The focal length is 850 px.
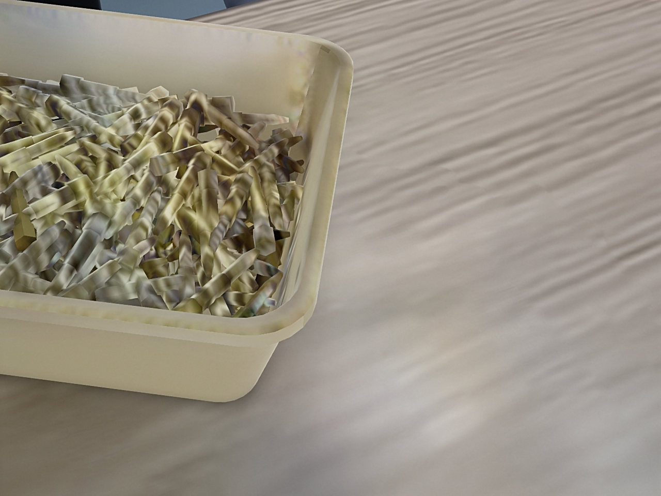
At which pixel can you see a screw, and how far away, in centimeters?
(109,270), 22.0 centimeters

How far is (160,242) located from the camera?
0.237 m

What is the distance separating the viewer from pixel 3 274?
21.8 cm

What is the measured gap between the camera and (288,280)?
0.218m

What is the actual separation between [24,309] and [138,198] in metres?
0.062

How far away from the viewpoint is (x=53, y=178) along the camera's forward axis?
9.87 inches

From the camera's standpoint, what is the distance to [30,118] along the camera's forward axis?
26.6 centimetres

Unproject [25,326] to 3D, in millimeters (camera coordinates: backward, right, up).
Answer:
(-200, -71, -18)

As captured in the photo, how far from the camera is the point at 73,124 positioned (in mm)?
262

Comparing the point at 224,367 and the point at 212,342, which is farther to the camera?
the point at 224,367

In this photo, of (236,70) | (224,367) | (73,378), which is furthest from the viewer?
(236,70)

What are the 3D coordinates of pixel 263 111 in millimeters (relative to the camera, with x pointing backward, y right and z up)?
(-278, -22, 44)

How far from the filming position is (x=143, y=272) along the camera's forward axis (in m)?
0.224

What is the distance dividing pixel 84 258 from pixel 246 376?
53 millimetres

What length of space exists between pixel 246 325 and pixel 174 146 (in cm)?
9.2

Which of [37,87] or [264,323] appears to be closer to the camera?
[264,323]

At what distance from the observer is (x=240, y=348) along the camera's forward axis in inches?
7.70

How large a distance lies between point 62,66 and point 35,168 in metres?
0.049
